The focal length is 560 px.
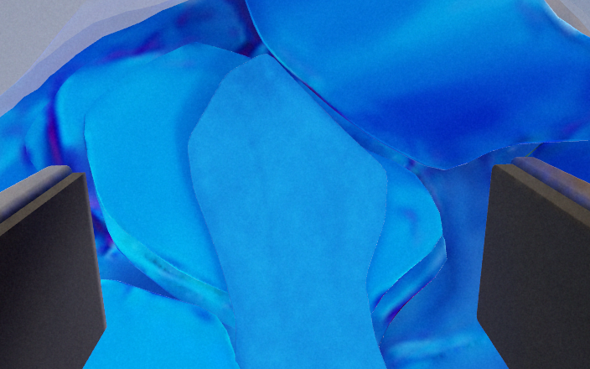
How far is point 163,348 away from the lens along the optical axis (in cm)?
16.6

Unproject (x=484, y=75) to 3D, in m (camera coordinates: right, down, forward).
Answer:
(0.051, -0.029, 0.153)

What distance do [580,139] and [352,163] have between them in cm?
6.2

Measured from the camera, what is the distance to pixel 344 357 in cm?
16.3

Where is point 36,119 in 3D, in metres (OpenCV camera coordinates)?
(-0.081, -0.020, 0.175)

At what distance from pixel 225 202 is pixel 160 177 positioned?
2.7cm

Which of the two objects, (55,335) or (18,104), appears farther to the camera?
(18,104)

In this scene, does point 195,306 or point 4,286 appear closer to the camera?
point 4,286

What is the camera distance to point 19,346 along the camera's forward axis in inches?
2.54

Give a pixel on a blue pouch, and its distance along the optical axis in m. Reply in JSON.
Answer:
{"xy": [256, 157], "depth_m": 0.169}

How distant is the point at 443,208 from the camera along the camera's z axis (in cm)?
18.9

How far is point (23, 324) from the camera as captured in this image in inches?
2.58

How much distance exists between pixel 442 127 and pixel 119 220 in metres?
0.105

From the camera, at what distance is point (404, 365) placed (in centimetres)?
18.3

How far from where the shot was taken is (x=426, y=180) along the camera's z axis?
19.0 cm

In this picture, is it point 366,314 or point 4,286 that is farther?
point 366,314

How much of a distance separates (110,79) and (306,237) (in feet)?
0.269

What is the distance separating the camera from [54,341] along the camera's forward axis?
7.4 centimetres
